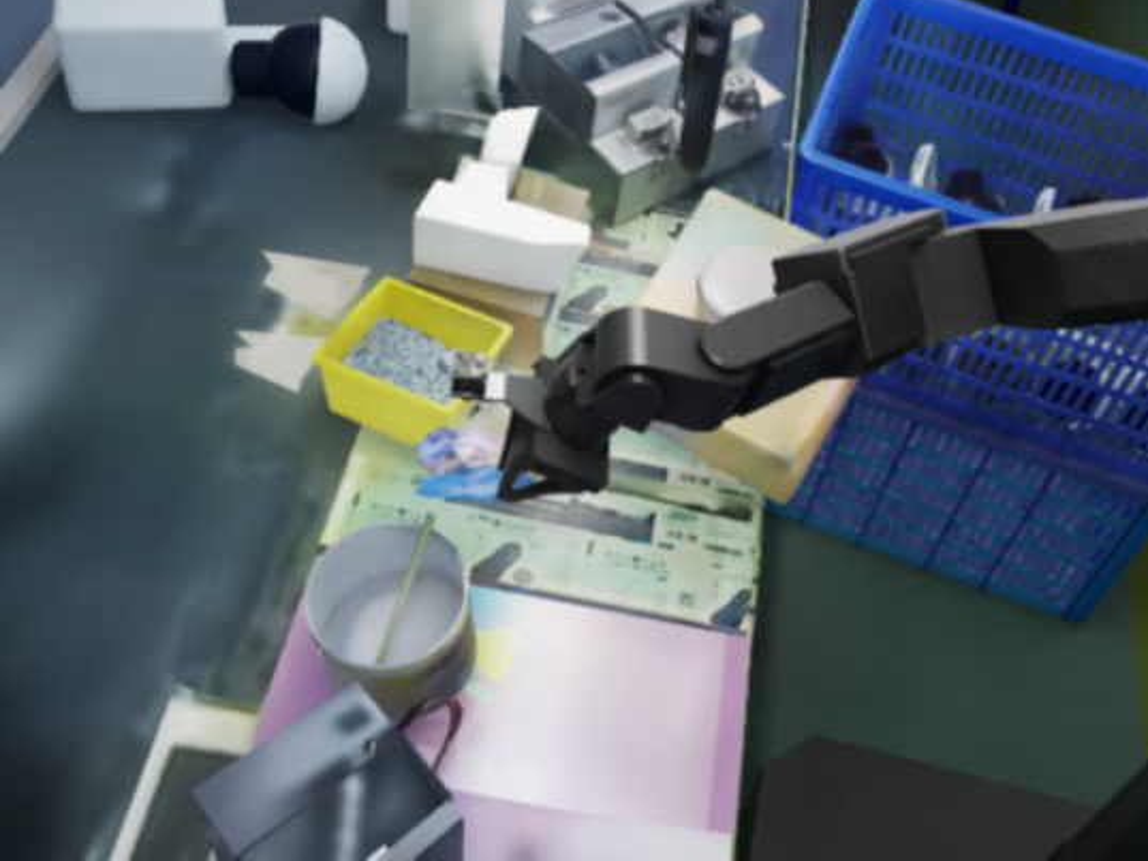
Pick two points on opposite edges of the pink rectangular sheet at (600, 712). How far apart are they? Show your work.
Actual size: about 23.7 cm
Edges: (463, 687), (741, 739)
Apparent size = sqrt((741 - 463)^2 + (739 - 687)^2) = 283 px
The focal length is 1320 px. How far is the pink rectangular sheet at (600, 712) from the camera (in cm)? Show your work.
Distance = focal length * actual size / apparent size = 1320 * 23.7 / 283 = 110.5 cm
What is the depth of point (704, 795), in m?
1.077
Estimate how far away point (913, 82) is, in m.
2.128
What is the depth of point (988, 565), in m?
2.242
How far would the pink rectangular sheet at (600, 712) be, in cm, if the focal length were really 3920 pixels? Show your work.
Distance = focal length * actual size / apparent size = 3920 * 23.7 / 283 = 328.3 cm
